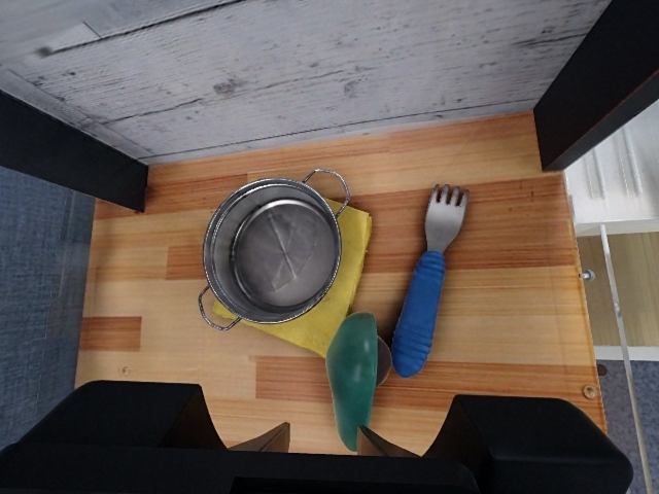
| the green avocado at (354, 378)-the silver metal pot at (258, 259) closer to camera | the green avocado |
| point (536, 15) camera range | 137 millimetres |
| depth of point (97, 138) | 228 millimetres |
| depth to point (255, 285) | 222 millimetres |
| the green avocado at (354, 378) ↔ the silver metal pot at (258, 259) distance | 115 millimetres |
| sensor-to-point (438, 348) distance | 195 millimetres |
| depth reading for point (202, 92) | 181 millimetres |
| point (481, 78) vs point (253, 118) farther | point (253, 118) |
